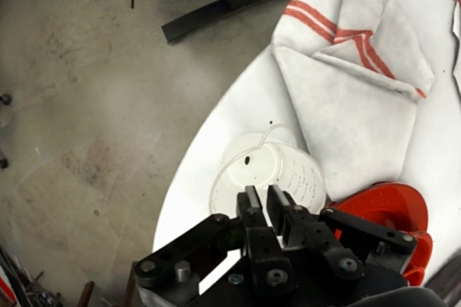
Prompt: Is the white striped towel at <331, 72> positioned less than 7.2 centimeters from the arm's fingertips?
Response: no

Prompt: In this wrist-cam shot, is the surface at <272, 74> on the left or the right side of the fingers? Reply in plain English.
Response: Going by the photo, right.

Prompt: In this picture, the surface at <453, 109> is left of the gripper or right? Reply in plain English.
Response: It's right for the surface at <453, 109>.

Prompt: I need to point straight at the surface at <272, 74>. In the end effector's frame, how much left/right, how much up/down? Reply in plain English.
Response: The gripper should go 2.2 centimeters to the right and 9.4 centimeters up.

